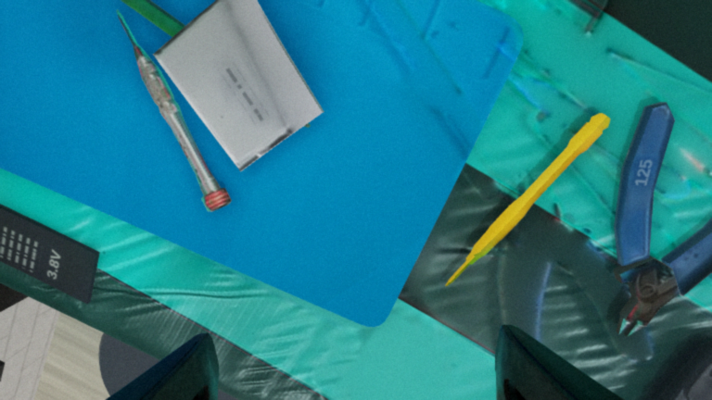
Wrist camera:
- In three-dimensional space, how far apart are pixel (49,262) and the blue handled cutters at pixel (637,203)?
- Straight line: 14 in.
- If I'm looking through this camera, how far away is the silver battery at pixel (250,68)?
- Somewhere near 8 in.
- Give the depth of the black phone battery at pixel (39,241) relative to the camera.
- Around 10 in.
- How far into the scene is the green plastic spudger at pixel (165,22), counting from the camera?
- 8 in from the camera.
